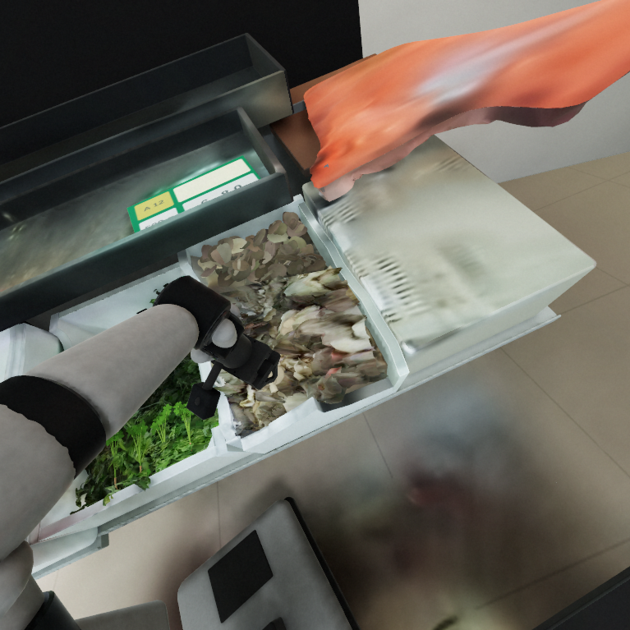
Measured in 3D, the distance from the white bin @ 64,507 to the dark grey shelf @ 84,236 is 641 millimeters.
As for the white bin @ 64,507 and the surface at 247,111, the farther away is the surface at 247,111.
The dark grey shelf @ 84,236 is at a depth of 683 millimeters.
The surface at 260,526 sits 995 millimeters from the camera.
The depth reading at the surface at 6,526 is 106 millimeters.
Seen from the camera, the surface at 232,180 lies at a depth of 680 millimeters.
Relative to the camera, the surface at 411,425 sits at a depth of 1275 millimeters.
